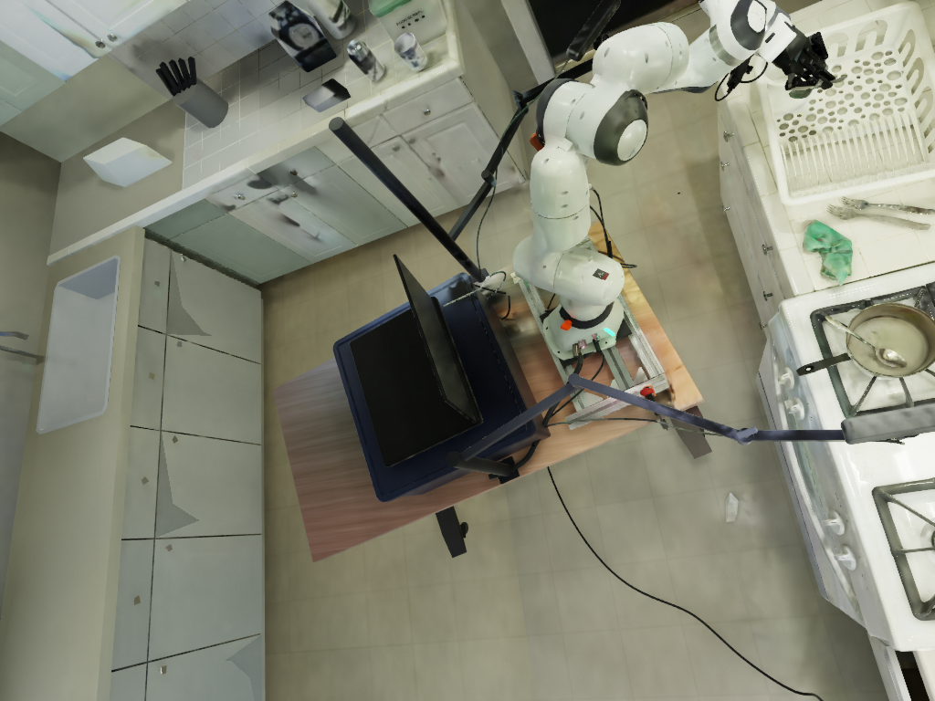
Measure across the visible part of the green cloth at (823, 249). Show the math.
Actual size ≈ 12.7 cm
Opposite edges: (803, 237), (851, 267)
Apparent size = √((851 - 803)² + (267 - 237)²) = 57 px
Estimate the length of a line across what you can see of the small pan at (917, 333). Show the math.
Actual size ≈ 13.9 cm
Opposite edges: (865, 372), (867, 307)
Apparent size = √((867 - 865)² + (372 - 307)²) = 65 px
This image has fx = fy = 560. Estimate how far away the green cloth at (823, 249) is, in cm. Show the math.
Distance from the camera = focal length × actual size / apparent size = 560 × 12.7 / 57 = 124.8 cm
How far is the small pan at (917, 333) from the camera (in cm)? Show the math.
Distance from the camera = focal length × actual size / apparent size = 560 × 13.9 / 65 = 119.8 cm
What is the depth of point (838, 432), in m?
0.938
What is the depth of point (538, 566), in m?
2.329
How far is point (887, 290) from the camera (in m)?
1.272
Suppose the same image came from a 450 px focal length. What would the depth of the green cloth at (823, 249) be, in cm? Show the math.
Distance from the camera = focal length × actual size / apparent size = 450 × 12.7 / 57 = 100.3 cm
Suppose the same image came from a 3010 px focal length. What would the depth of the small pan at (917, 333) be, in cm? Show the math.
Distance from the camera = focal length × actual size / apparent size = 3010 × 13.9 / 65 = 643.7 cm
